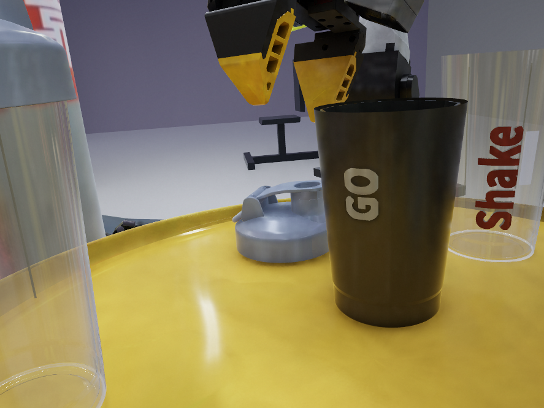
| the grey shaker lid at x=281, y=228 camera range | 37.8 cm |
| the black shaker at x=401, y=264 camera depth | 25.4 cm |
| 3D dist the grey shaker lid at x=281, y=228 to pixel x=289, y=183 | 5.4 cm |
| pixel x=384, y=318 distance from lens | 26.9 cm |
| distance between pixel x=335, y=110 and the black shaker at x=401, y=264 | 10.9 cm |
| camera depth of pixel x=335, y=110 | 29.3 cm |
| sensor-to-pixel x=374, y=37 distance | 52.7 cm |
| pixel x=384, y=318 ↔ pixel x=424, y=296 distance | 2.7 cm |
